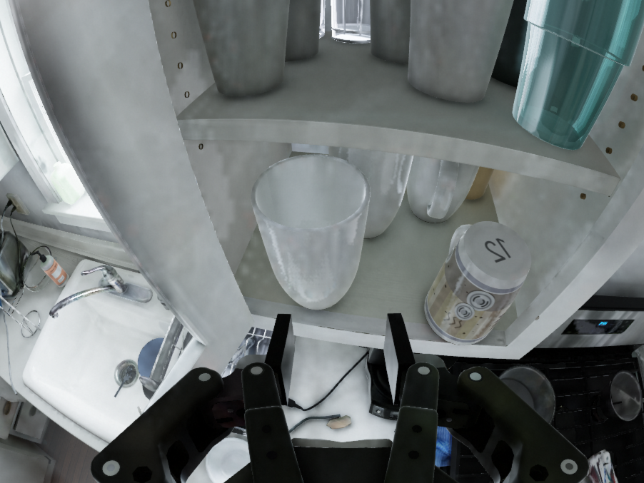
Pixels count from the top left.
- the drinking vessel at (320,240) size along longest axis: 139 mm
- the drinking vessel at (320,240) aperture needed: 87 mm
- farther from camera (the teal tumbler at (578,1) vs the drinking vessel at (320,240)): The drinking vessel
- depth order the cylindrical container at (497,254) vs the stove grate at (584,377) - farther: The stove grate
